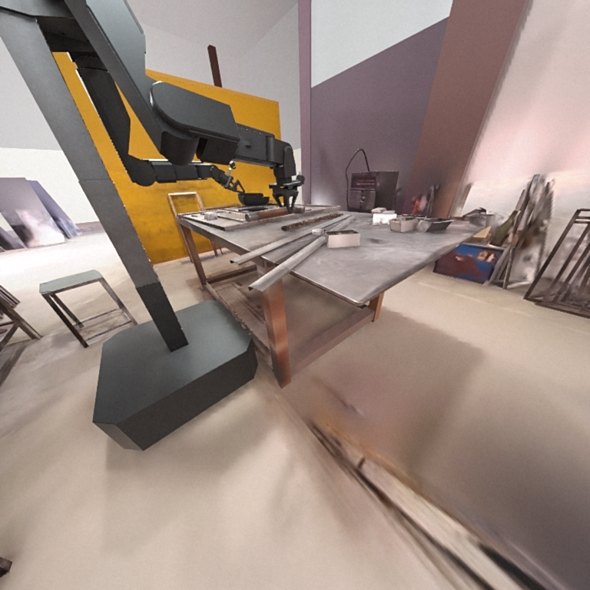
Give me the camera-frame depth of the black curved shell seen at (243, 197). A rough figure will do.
around 167 cm
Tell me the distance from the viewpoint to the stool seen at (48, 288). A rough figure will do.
around 114 cm
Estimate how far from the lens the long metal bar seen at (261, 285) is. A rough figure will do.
around 37 cm
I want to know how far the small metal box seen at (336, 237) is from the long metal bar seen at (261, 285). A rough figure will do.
around 32 cm
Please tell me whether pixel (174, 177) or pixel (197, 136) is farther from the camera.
pixel (174, 177)
